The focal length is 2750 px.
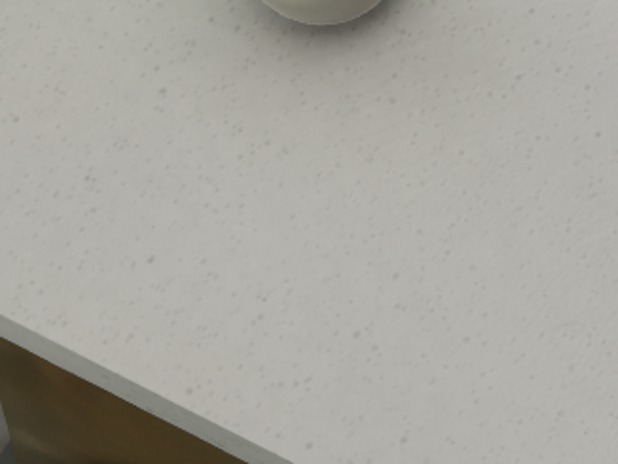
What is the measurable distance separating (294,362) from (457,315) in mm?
78

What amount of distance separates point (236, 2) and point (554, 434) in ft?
0.947

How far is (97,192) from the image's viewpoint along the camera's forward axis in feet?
4.351

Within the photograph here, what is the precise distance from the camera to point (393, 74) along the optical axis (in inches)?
52.41

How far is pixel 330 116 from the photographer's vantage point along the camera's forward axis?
52.18 inches

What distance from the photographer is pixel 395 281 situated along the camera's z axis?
1.275m

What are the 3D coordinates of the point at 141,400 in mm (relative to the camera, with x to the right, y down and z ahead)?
(-79, 79, 1290)

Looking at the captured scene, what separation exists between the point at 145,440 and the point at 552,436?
1.906ft

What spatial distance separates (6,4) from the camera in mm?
1390

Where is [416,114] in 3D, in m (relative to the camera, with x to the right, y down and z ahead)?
(0.051, -0.056, 1.318)

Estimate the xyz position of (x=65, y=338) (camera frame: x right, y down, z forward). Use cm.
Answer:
(-11.4, 5.0, 129.0)

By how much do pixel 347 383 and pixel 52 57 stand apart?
24.3 centimetres

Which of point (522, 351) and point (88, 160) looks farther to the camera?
point (88, 160)

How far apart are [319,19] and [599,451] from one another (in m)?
0.260

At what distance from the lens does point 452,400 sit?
1.241 metres

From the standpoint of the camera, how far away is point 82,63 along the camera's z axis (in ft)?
4.477

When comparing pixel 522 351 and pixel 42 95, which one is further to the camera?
pixel 42 95

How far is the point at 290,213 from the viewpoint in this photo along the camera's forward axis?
1.303 m

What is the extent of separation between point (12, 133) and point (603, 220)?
29.6 centimetres

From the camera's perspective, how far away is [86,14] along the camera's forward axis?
1.379 meters
